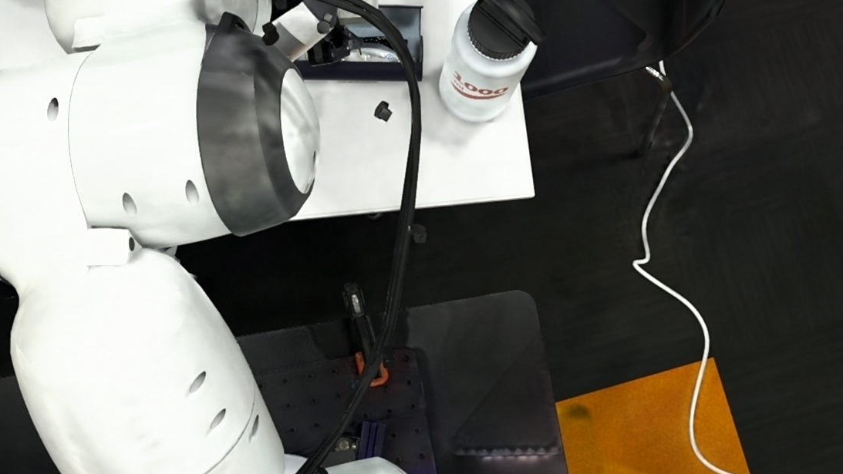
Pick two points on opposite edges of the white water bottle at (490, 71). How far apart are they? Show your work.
Real span ≈ 9.2 cm
Endpoints: (448, 48), (517, 86)
Span in pixels = √((517 − 448)² + (86 − 48)²) = 79 px
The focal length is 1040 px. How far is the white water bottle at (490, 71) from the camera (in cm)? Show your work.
Distance = focal length × real span / span in pixels = 1040 × 9.2 / 79 = 121.1 cm
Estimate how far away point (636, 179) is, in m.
2.062
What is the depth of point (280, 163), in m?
0.522
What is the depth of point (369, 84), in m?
1.281
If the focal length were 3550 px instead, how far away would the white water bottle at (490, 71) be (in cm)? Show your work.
Distance = focal length × real span / span in pixels = 3550 × 9.2 / 79 = 413.4 cm
